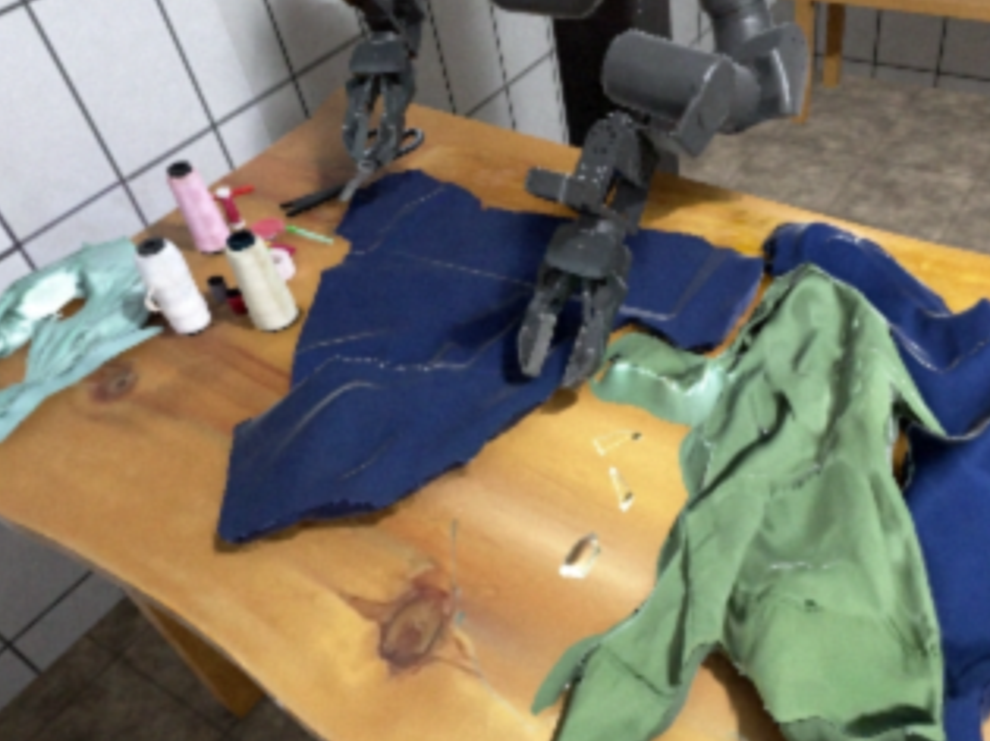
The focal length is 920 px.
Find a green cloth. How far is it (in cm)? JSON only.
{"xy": [828, 375], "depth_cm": 96.4}
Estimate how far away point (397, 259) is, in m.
1.249
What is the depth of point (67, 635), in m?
1.881
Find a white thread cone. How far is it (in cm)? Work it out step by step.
Pixel: (158, 255)
Edges: (144, 241), (191, 335)
Size in pixels = sqrt((191 - 144)^2 + (335 - 241)^2) = 105 px
Actual size ≈ 12.9 cm
Depth = focal length * actual size / size in pixels = 920 * 12.9 / 105 = 113.0 cm
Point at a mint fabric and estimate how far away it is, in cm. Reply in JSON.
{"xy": [45, 375], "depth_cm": 114.0}
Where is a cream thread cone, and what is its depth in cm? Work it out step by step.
Pixel: (268, 312)
Edges: (234, 232), (282, 329)
Size in pixels = sqrt((282 - 234)^2 + (329 - 232)^2) = 108 px
Actual size ≈ 13.1 cm
Depth = focal length * actual size / size in pixels = 920 * 13.1 / 108 = 111.6 cm
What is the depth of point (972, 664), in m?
0.718
